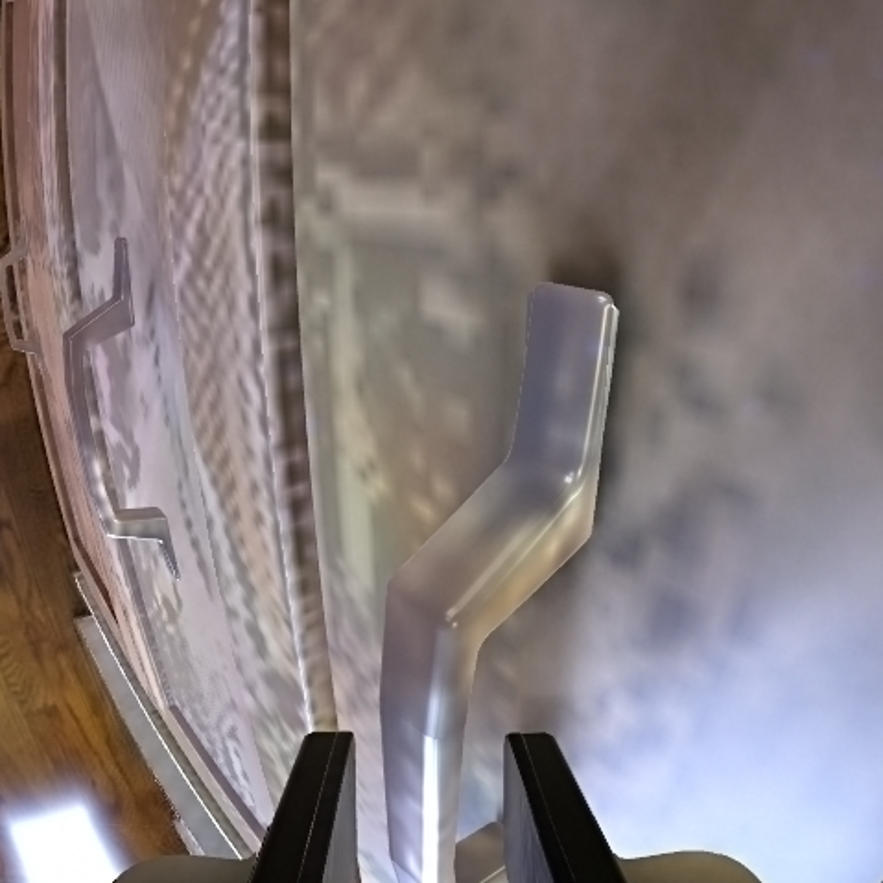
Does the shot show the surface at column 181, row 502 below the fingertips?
No.
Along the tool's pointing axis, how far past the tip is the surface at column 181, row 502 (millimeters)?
Around 168 mm.
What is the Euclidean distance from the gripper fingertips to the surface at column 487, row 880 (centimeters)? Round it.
Around 4 cm.
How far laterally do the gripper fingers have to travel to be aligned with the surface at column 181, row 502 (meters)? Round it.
Left by 0.09 m.
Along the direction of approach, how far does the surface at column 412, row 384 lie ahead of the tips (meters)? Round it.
Around 0.02 m.
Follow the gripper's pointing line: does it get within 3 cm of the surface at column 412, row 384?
No.
